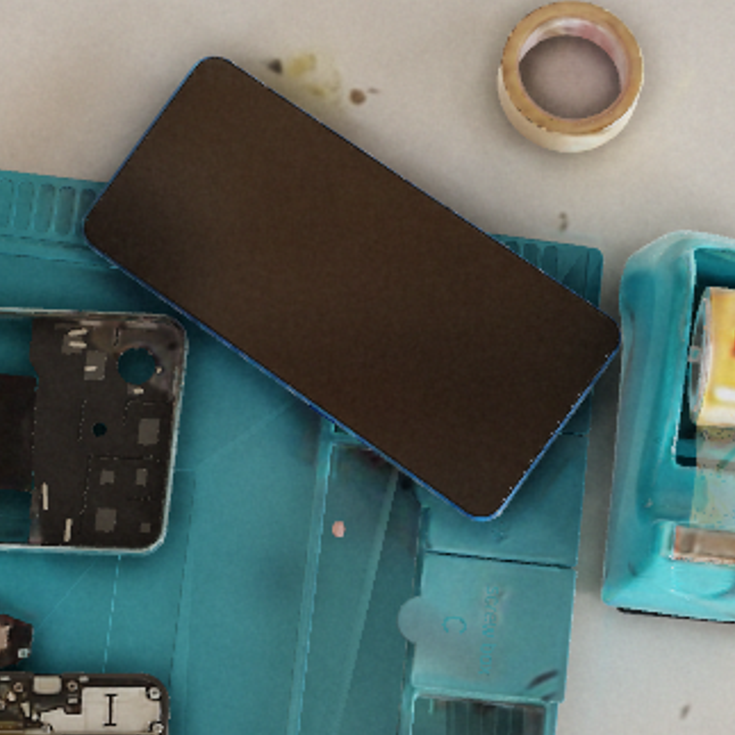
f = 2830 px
true width of the black phone at pixel (x=324, y=242) ... 77 millimeters
the beige tape roll at pixel (x=547, y=21) depth estimate ... 915 millimeters
the beige tape roll at pixel (x=547, y=21) / the opened smartphone at pixel (x=32, y=711) distance ... 273 millimeters
the black phone at pixel (x=324, y=242) end-to-end length ... 164 millimeters
